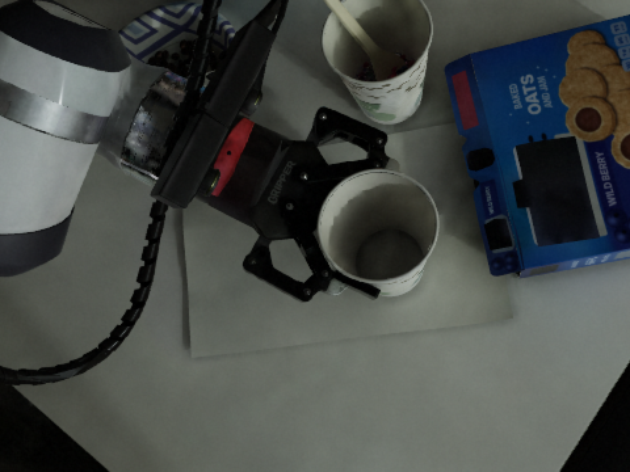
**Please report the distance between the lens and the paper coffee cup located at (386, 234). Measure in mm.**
Depth: 643mm.

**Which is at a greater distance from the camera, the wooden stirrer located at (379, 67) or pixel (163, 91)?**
Probably the wooden stirrer located at (379, 67).

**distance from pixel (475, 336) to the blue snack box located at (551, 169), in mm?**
Looks like 151mm.

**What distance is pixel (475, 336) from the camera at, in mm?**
Estimated at 616mm.

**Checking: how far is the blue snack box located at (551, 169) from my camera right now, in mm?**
It's about 596mm away.

